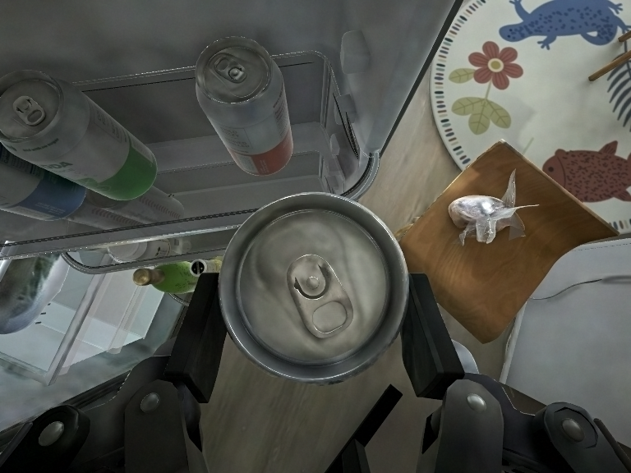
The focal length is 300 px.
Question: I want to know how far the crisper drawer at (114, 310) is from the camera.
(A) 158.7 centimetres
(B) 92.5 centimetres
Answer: B

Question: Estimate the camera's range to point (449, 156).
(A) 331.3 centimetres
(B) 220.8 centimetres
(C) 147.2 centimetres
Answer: C

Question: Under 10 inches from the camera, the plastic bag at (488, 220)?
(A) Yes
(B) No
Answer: B

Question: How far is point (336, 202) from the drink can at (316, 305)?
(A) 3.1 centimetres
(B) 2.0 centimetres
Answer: A

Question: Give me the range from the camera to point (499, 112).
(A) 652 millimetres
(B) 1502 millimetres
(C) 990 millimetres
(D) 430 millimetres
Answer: B

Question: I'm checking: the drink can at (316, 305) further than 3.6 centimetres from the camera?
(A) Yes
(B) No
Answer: A

